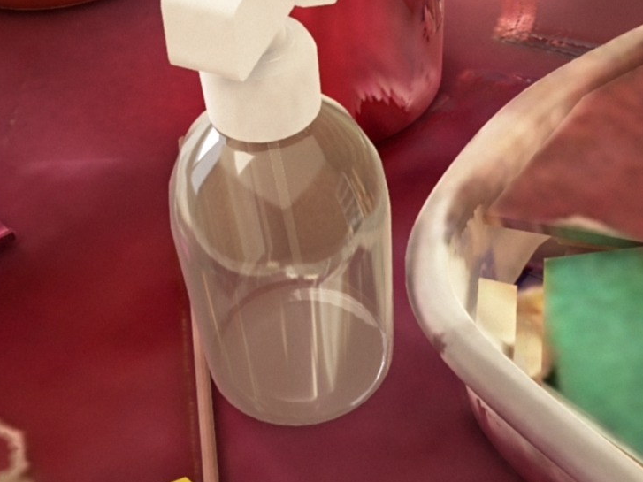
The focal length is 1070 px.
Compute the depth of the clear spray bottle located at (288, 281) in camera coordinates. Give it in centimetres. 26.1 centimetres
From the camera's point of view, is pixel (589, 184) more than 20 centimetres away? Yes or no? yes
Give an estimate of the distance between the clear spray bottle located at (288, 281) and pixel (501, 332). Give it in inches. 2.4 inches
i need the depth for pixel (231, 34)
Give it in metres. 0.215 metres
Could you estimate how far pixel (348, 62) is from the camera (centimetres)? 35.7 centimetres
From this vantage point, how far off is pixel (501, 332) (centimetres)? 28.0 centimetres
